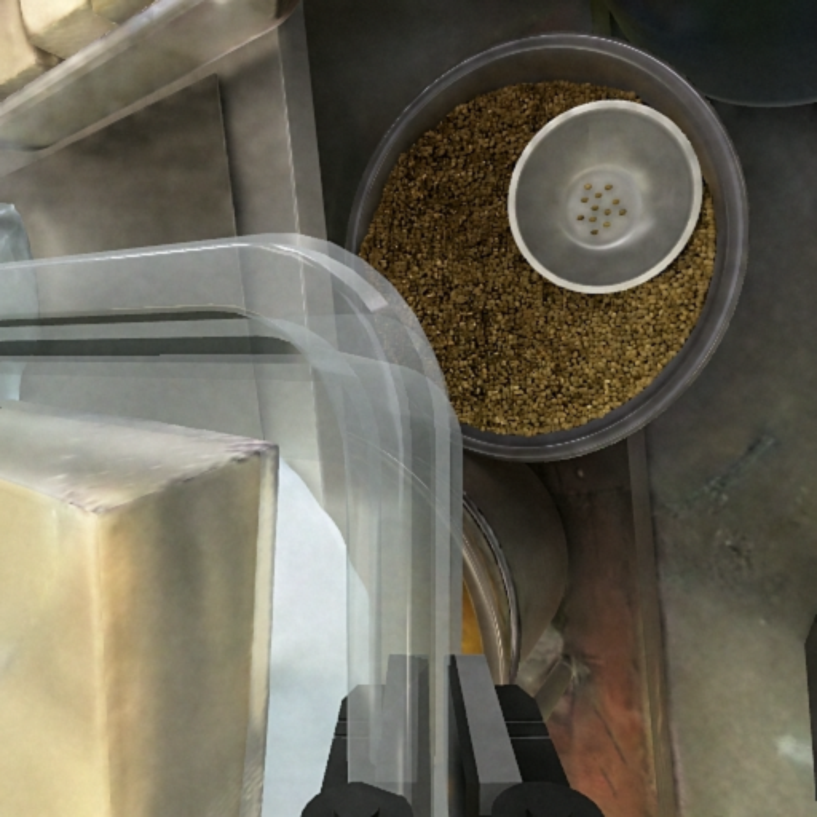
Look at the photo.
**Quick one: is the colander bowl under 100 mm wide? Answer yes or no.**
No

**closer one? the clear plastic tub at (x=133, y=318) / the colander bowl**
The clear plastic tub

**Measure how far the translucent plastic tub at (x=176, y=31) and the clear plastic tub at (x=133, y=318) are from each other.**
458 mm

